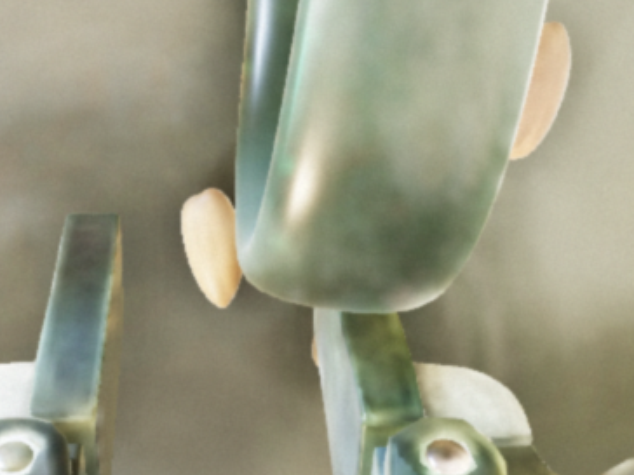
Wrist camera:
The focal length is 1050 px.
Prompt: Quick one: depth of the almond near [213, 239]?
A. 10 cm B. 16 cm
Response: B

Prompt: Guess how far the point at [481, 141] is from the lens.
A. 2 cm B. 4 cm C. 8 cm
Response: C

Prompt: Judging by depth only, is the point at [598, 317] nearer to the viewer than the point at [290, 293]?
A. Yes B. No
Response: B

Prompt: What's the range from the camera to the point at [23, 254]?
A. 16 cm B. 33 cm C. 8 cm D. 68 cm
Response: A

